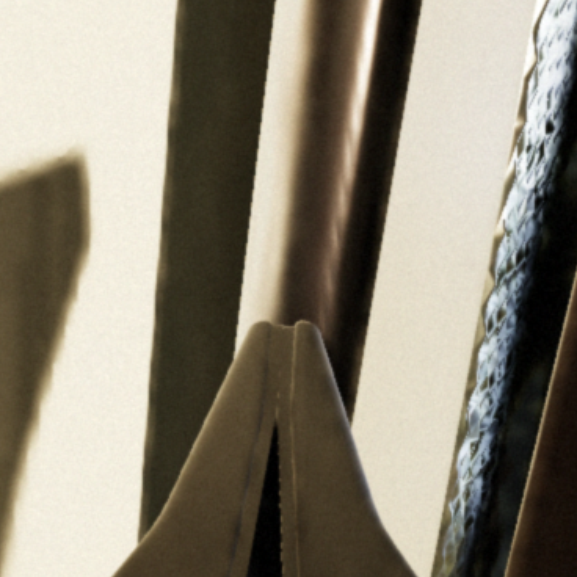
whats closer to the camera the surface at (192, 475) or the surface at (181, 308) surface at (192, 475)
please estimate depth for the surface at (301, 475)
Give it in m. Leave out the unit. 0.085
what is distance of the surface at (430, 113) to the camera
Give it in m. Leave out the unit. 0.226
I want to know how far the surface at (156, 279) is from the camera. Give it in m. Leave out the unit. 0.152
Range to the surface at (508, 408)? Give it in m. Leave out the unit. 0.351
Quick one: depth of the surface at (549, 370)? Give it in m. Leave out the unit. 0.391
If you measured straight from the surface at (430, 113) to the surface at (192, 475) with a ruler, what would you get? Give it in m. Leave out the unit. 0.152
